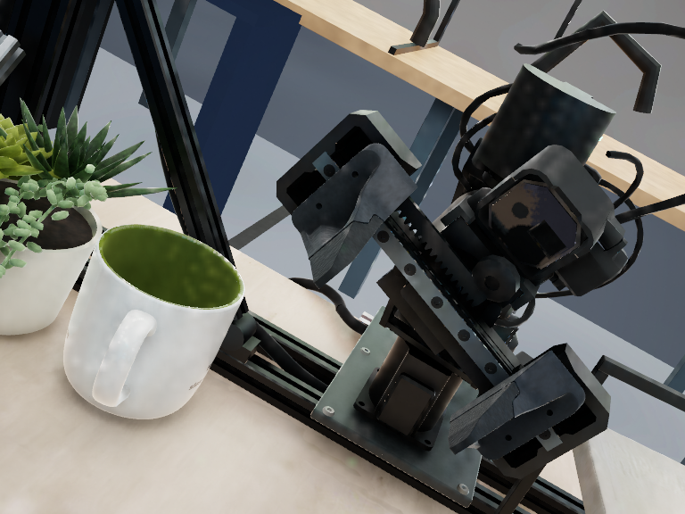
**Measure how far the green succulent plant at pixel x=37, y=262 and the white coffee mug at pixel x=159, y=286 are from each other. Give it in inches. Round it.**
3 in

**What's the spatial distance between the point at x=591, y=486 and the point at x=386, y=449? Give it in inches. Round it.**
7 in

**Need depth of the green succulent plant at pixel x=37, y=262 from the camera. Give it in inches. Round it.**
20 in

